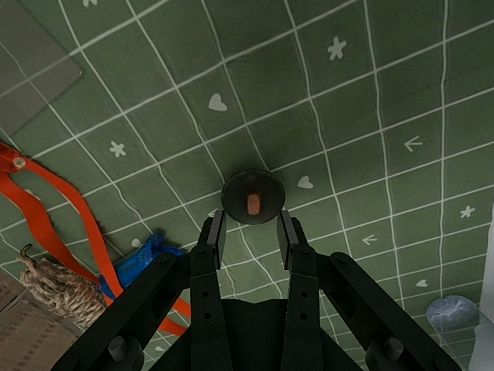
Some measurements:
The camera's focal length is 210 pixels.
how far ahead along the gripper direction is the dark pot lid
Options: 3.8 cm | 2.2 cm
3.8 cm
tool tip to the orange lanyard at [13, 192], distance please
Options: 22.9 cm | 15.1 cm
22.9 cm
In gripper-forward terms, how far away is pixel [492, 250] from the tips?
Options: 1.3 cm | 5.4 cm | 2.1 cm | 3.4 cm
5.4 cm
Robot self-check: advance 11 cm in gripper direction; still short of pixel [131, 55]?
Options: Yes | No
No
